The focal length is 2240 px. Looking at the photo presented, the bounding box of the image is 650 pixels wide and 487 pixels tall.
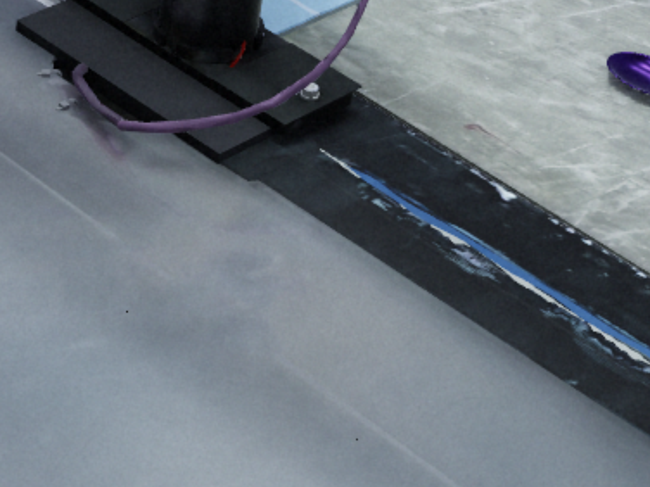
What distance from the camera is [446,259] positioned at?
4.194ft

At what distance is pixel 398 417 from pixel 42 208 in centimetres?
24.7

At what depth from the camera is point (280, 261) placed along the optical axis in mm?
1256

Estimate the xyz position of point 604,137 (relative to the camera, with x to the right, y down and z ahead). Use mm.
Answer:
(175, -67, 1410)

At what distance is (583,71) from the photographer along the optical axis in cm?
146.9

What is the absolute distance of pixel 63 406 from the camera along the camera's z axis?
1.14m

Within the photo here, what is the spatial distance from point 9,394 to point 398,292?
0.772ft

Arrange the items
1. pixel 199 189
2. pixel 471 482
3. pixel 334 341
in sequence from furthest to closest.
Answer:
pixel 199 189
pixel 334 341
pixel 471 482

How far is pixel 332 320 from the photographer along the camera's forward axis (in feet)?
4.01

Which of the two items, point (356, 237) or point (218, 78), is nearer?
point (356, 237)

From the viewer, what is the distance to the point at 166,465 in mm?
1112

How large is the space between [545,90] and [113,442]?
454 millimetres

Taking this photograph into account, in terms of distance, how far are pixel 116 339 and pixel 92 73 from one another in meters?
0.25

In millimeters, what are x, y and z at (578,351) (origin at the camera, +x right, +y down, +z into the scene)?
(138, 59, 1228)

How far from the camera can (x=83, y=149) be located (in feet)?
4.32

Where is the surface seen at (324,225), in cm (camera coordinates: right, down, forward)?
(0.0, -1.0, 128.9)

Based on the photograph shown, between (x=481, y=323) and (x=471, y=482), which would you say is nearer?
(x=471, y=482)

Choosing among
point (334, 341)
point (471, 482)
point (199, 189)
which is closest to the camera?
point (471, 482)

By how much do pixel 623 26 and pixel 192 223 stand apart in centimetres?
39.7

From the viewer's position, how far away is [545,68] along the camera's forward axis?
146.6 centimetres

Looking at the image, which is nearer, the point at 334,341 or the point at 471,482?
the point at 471,482

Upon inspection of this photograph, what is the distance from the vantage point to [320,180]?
4.341 feet

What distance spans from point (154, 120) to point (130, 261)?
0.454ft
